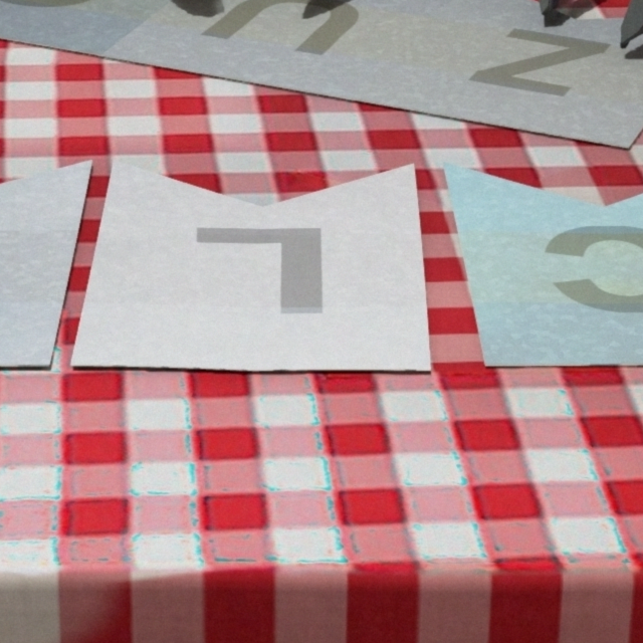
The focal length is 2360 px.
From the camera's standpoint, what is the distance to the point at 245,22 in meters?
1.03

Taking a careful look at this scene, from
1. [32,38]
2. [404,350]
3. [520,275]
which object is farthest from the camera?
[32,38]

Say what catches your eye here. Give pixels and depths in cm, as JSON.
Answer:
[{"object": "grey pennant", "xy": [554, 68], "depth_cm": 98.7}, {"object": "white pennant", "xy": [300, 294], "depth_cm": 80.4}]

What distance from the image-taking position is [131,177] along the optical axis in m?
0.88

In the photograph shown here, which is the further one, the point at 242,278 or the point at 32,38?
the point at 32,38

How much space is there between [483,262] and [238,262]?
86 mm

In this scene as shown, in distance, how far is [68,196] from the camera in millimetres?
868

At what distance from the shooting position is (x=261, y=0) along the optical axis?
1.05 m

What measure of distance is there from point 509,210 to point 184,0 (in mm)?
247

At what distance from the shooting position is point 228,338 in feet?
2.55

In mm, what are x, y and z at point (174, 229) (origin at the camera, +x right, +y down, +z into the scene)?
(-53, -33, 846)

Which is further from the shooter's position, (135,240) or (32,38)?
(32,38)

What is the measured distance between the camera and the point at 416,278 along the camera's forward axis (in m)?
0.81

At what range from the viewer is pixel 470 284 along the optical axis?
81.3cm

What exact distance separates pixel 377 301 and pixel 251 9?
279mm

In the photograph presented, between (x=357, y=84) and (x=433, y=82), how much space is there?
3.2 centimetres

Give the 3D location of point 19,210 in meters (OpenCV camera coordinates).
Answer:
(-0.109, -0.040, 0.857)

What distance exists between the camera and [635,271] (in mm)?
825
